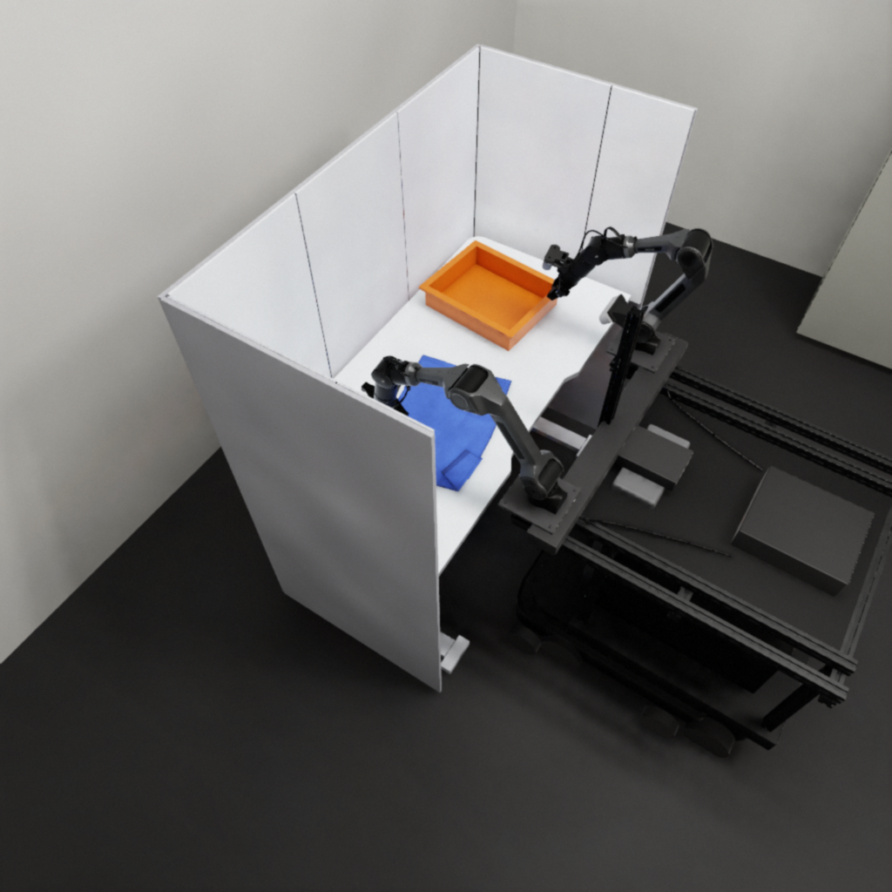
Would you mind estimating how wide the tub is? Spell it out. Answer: thirty-five centimetres
